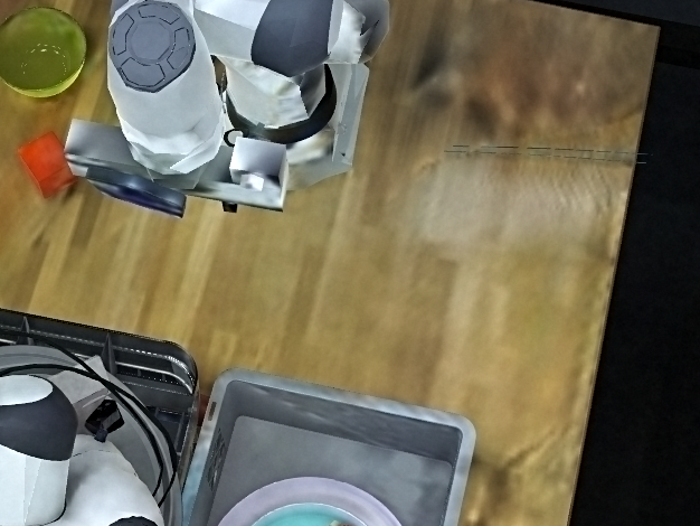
I want to know how far the yellow-green bowl seen at x=25, y=41 is from the camera. A rough figure will do. Say it as you would aloud.
Two hundred twenty-two centimetres.
What is the distance between the camera and the red-orange block seen at x=49, y=163? A rough figure will do. Say it as you would aloud.
Two hundred eleven centimetres.
Camera-to-surface at x=11, y=28 range? A rough figure will do. Say it as you would aloud.
Two hundred nineteen centimetres.
How distant is the yellow-green bowl seen at x=25, y=41 from the red-orange block seen at x=49, y=163? A rough figure will do. Say it as you would aloud.
Twenty centimetres.
Could you estimate how much farther the surface at x=6, y=56 is from the camera than the surface at x=453, y=430? A rough figure will do. Say it as you would aloud.
Twenty-nine centimetres.
Please give distance of the surface at x=6, y=56 from the surface at x=181, y=525. A rough figure will do. Say it as you would aloud.
Seventy centimetres.
Please tell me the depth of the surface at x=405, y=471 as seen from the camera. A rough figure will do. Say it as you would aloud.
Two hundred centimetres.
